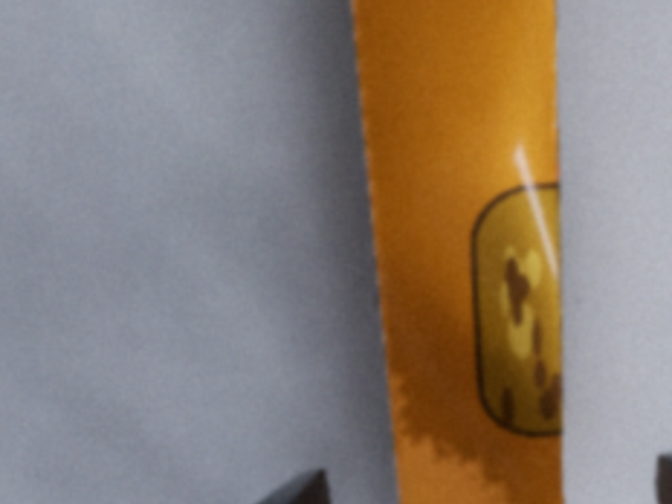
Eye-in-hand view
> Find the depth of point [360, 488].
205 millimetres.
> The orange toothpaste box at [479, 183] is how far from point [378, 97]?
26 millimetres.
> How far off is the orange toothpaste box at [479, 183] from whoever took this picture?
138 millimetres.
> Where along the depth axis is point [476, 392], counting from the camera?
147 millimetres.
